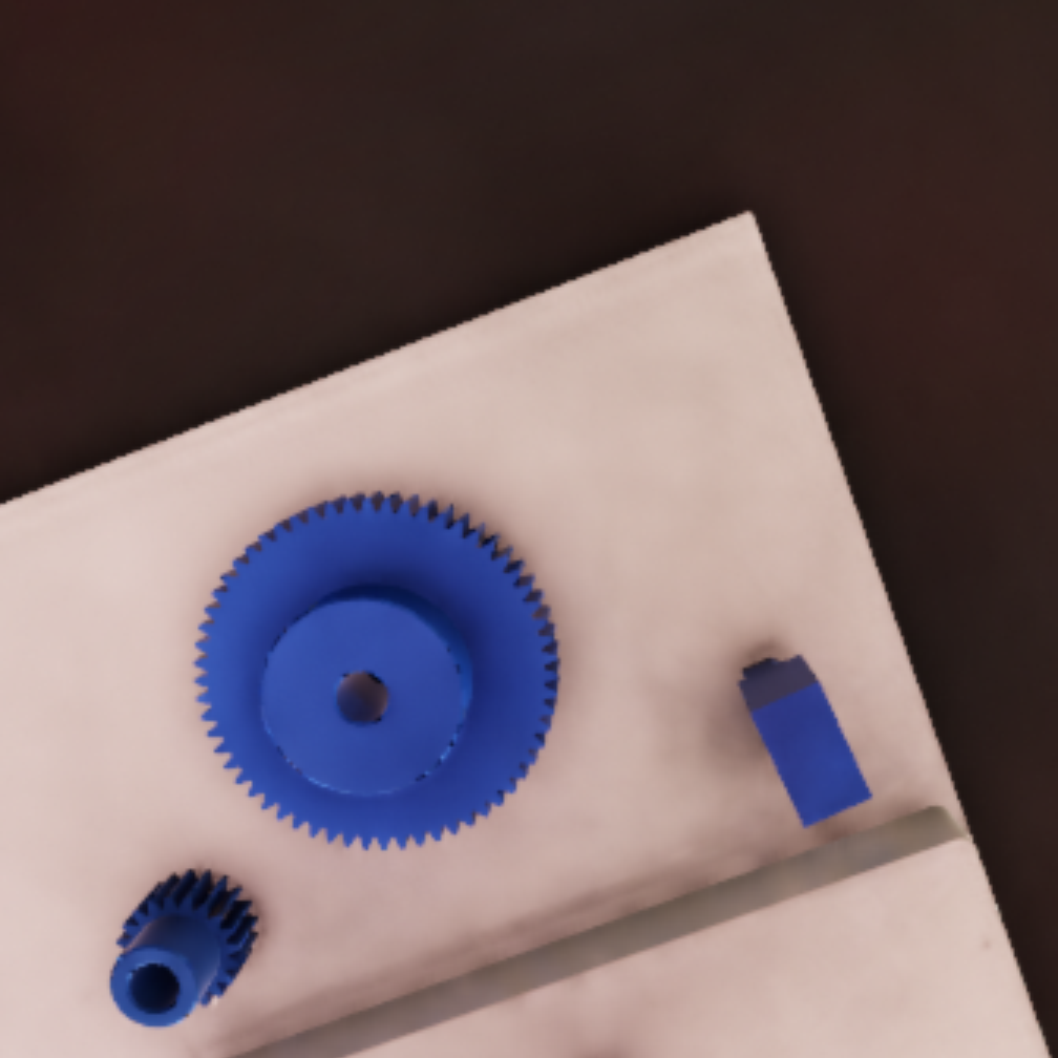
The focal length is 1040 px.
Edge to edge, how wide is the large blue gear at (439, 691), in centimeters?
Approximately 6.2 centimeters.

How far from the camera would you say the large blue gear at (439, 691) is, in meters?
Approximately 0.168 meters.

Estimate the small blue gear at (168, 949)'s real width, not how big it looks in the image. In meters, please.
Approximately 0.021 meters.

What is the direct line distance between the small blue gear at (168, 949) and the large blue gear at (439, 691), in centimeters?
Approximately 6.4 centimeters.

